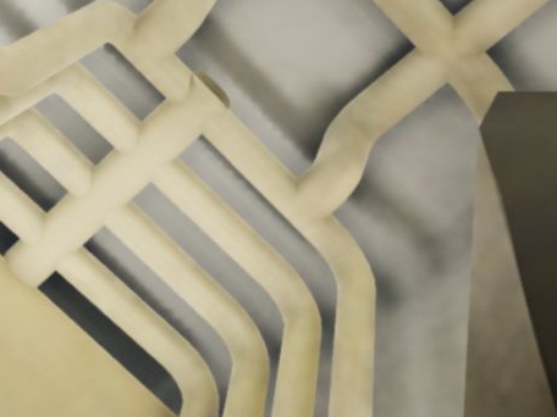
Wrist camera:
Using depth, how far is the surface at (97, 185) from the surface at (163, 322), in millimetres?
20 millimetres.
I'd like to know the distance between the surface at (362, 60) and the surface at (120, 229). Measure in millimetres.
35 millimetres.
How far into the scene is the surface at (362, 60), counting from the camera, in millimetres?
161 millimetres.
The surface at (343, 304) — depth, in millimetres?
145 millimetres.
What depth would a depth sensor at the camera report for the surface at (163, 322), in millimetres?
162 millimetres.
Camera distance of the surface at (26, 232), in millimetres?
156 millimetres.
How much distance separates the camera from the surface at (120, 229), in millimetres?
154 millimetres.
